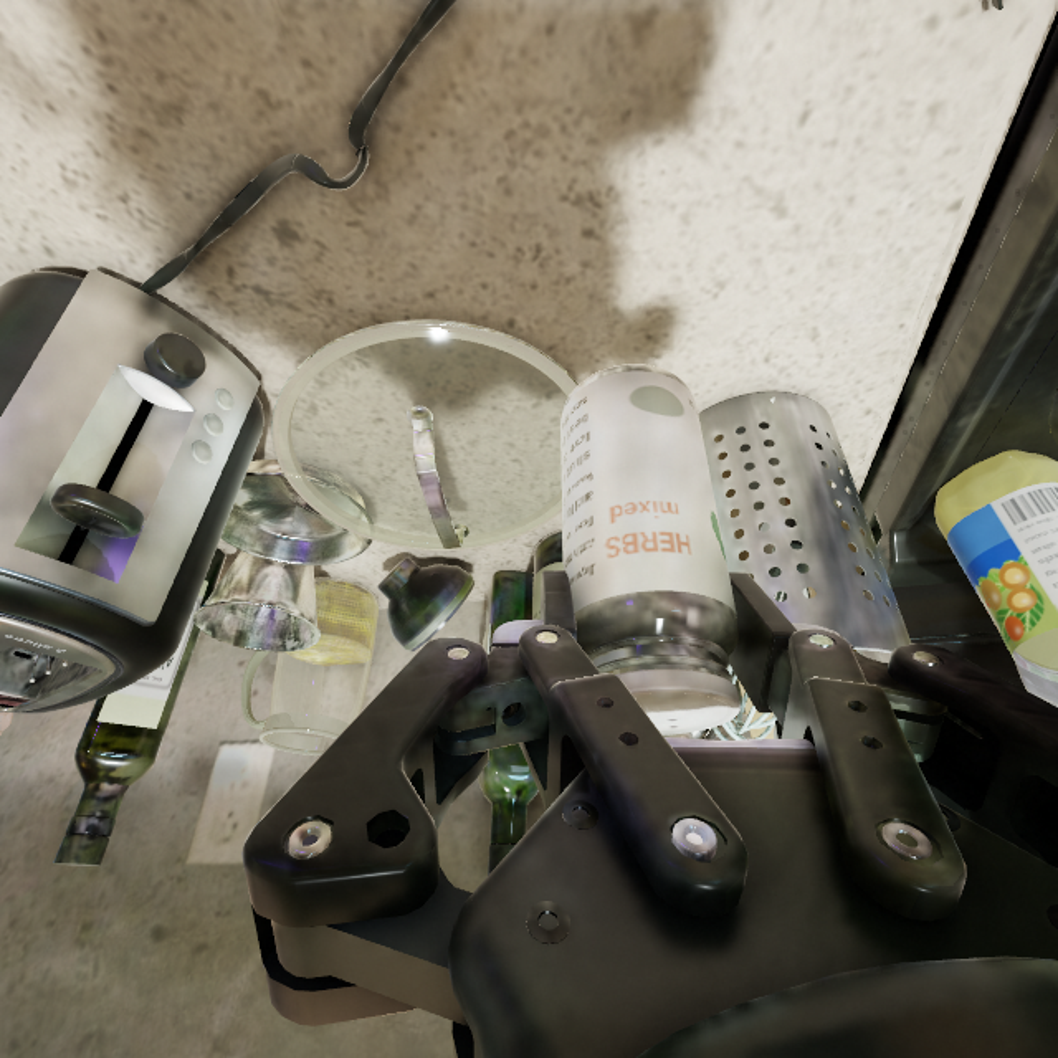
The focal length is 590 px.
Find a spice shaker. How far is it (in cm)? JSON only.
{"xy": [655, 561], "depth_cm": 14.6}
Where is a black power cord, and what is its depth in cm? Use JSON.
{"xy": [255, 194], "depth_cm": 28.3}
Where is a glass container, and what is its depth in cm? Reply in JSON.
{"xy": [336, 683], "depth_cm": 57.6}
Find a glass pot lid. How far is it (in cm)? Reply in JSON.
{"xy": [430, 409], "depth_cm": 37.3}
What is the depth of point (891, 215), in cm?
29.8
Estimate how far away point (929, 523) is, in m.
0.436
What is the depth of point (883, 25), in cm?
23.5
